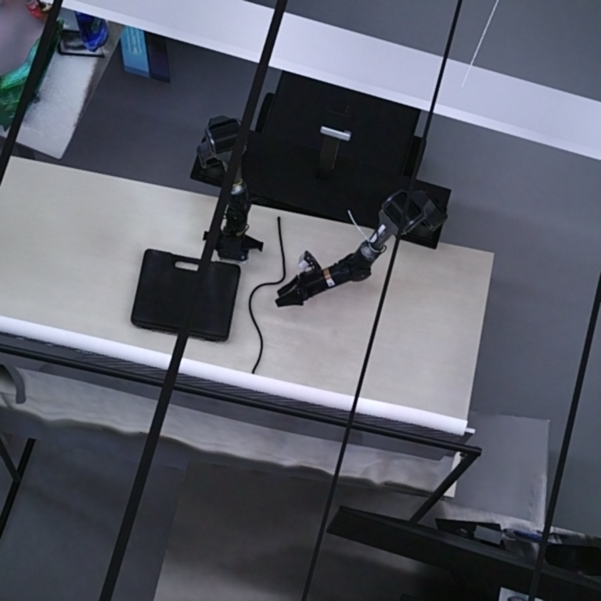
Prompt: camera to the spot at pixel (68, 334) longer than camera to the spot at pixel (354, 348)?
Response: No

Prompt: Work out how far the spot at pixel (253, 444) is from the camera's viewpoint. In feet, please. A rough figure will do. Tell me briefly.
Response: It's 14ft away.

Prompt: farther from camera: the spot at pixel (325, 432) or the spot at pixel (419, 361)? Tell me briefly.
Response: I'd go with the spot at pixel (419, 361).

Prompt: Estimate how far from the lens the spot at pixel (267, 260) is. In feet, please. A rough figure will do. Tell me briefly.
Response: The camera is 15ft from the spot at pixel (267, 260).

